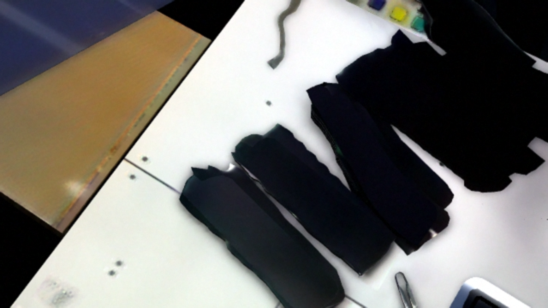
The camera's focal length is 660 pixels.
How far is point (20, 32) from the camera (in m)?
1.318
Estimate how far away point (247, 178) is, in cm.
115.7
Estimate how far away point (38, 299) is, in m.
1.099
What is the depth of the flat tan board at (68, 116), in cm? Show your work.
True size ≈ 44.4 cm
Edge pixels: (7, 196), (147, 15)
Size in the image = sqrt((147 - 7)^2 + (196 - 15)^2) = 229 px
Distance from the camera = focal length * true size / size in the image = 660 * 44.4 / 229 = 128.0 cm
